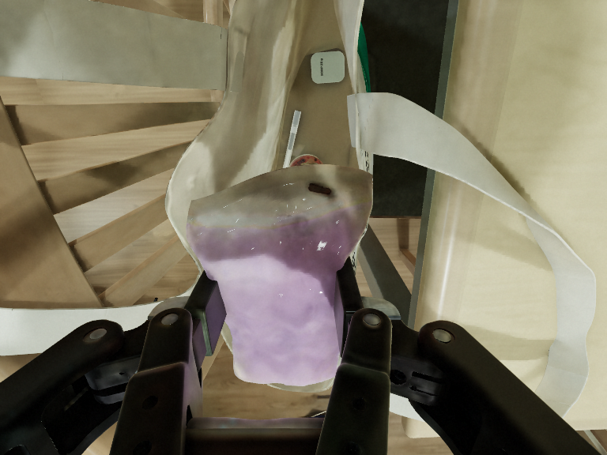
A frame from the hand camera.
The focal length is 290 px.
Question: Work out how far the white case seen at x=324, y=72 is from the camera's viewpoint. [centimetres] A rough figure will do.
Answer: It's about 46 cm away.

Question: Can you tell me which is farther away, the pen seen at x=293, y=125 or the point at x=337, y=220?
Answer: The farther one is the pen seen at x=293, y=125.

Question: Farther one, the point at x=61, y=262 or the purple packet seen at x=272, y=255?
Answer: The point at x=61, y=262 is the more distant one.

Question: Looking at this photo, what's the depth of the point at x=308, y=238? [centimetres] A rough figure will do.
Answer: Roughly 11 cm.

